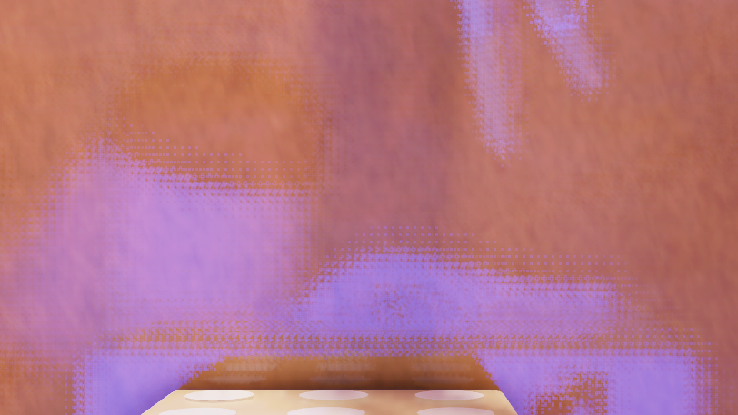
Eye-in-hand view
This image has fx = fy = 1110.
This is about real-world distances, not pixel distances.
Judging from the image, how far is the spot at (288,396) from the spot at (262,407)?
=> approximately 1.2 cm
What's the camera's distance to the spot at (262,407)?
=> approximately 16.9 cm
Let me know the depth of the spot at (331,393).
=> approximately 18.1 cm
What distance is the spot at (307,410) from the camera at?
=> approximately 16.3 cm
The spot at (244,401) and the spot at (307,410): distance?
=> approximately 1.6 cm
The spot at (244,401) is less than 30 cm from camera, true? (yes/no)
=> yes
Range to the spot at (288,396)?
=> approximately 18.0 cm
